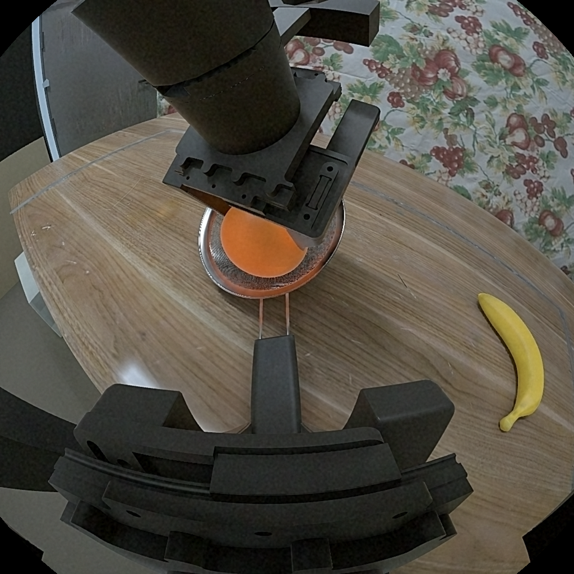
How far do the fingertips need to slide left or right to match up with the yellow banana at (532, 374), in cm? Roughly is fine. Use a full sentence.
The lateral shift required before the jaws line up with the yellow banana at (532, 374) is 28 cm to the right.
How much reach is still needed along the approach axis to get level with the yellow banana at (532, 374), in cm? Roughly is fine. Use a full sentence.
The forward offset of the yellow banana at (532, 374) from the gripper's fingertips along the approach axis is 1 cm.
